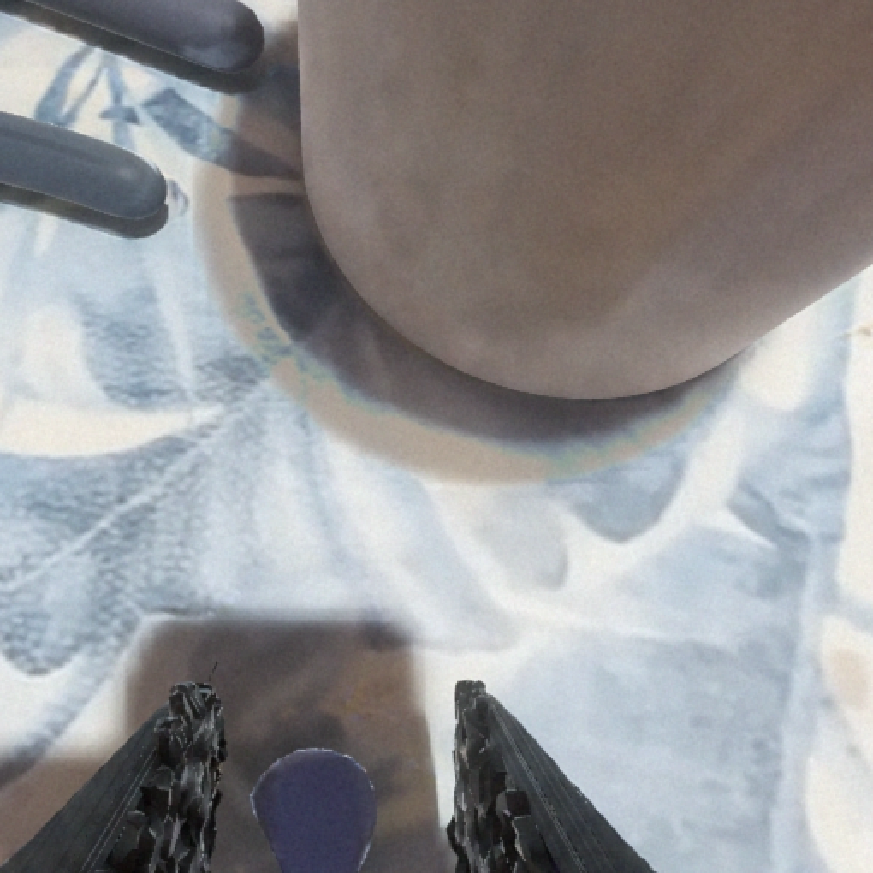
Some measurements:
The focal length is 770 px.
Prompt: In the end effector's frame, what displacement reaches the flat blue tile @ (319,808)?
[A] left by 0 cm / up by 3 cm / forward by 1 cm
[B] left by 0 cm / down by 3 cm / forward by 1 cm
Response: B

Prompt: In the end effector's frame, what displacement reaches the dark handled pliers @ (165,7)?
[A] left by 3 cm / down by 9 cm / forward by 9 cm
[B] left by 3 cm / up by 9 cm / forward by 9 cm
[C] right by 3 cm / up by 9 cm / forward by 9 cm
[D] right by 3 cm / down by 9 cm / forward by 9 cm
Response: B

Prompt: In the end effector's frame, what displacement reaches the surface at (509,278)?
[A] left by 2 cm / up by 5 cm / forward by 3 cm
[B] right by 2 cm / up by 5 cm / forward by 3 cm
[C] left by 2 cm / down by 5 cm / forward by 3 cm
[D] right by 2 cm / down by 5 cm / forward by 3 cm
Response: B

Prompt: In the end effector's frame, what displacement reaches the surface at (303,836)?
[A] left by 1 cm / down by 3 cm / forward by 1 cm
[B] left by 1 cm / up by 3 cm / forward by 1 cm
Response: A

